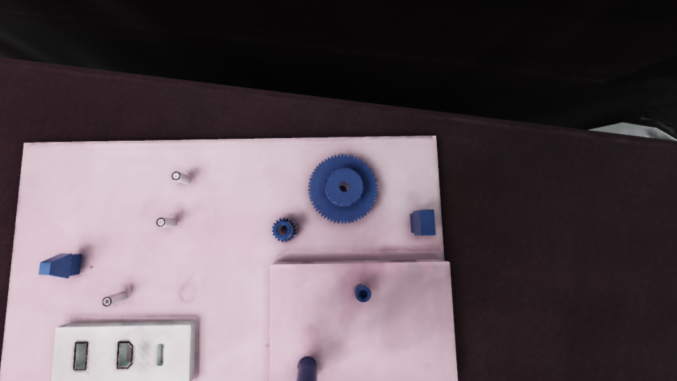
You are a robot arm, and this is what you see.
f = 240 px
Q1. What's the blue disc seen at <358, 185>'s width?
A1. Just about 5.9 cm.

